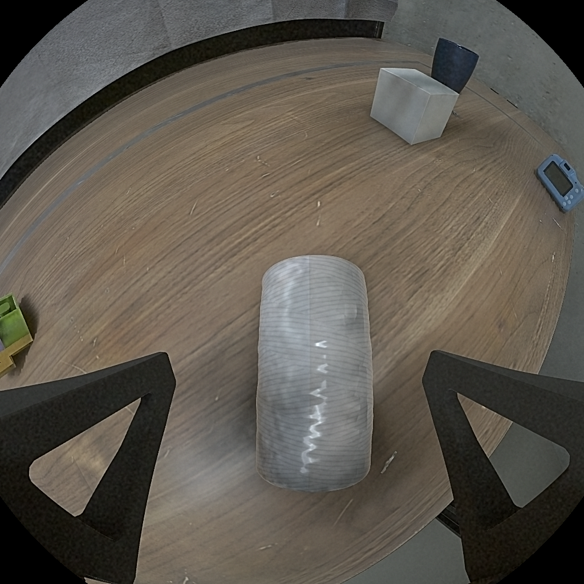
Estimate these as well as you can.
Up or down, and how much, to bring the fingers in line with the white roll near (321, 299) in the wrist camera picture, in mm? up: 16 millimeters
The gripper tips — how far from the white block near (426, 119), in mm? ~258 millimeters
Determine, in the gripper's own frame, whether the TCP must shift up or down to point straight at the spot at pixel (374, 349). down
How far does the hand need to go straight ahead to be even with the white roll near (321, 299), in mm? ~23 millimeters
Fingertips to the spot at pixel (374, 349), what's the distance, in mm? ~74 millimeters
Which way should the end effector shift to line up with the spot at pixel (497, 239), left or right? right
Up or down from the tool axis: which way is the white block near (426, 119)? up
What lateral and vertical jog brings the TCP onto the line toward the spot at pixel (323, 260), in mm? right: 10 millimeters, up: 29 millimeters
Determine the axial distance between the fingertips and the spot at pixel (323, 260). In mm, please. ~35 millimeters
